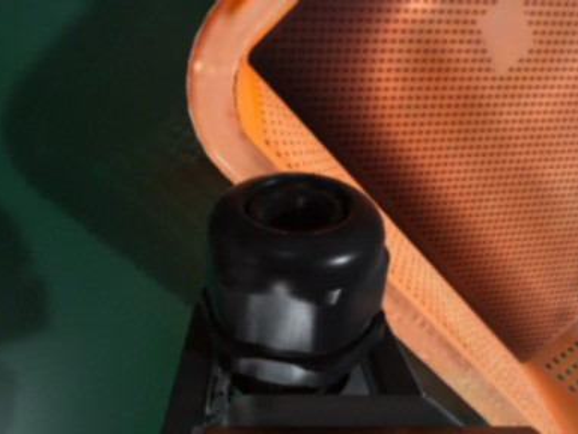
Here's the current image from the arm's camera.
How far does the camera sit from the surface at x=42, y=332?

Looks like 0.270 m.

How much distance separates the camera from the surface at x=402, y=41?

Close to 0.256 m.

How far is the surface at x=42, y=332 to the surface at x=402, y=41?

About 0.233 m.

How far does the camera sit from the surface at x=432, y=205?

I'd estimate 0.299 m.

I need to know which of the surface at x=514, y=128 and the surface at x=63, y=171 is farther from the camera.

the surface at x=514, y=128

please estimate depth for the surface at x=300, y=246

Close to 0.100 m.

